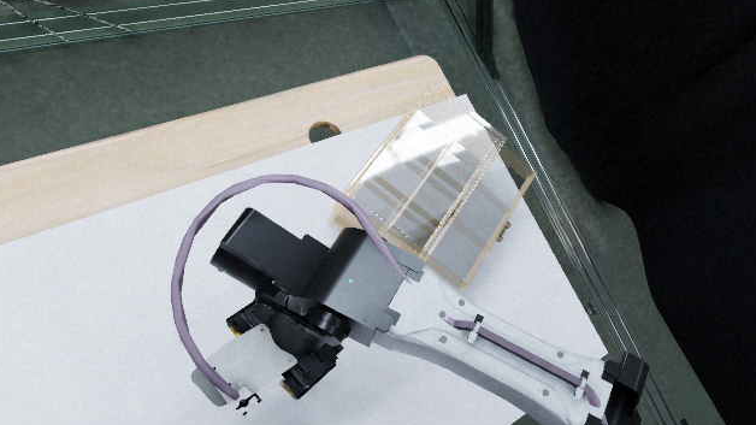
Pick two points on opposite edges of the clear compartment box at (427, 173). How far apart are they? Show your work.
Real size ~ 20.3 cm
Edges: (385, 139), (503, 233)
Size in the image = sqrt((503 - 385)**2 + (233 - 139)**2) = 151 px
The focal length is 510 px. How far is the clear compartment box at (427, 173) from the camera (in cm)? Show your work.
Depth = focal length * real size / size in the image = 510 * 20.3 / 151 = 68.6 cm
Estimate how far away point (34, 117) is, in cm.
116.8
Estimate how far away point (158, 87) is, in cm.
128.4
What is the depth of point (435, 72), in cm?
86.9
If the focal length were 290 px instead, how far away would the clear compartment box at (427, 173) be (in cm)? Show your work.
Depth = focal length * real size / size in the image = 290 * 20.3 / 151 = 39.0 cm
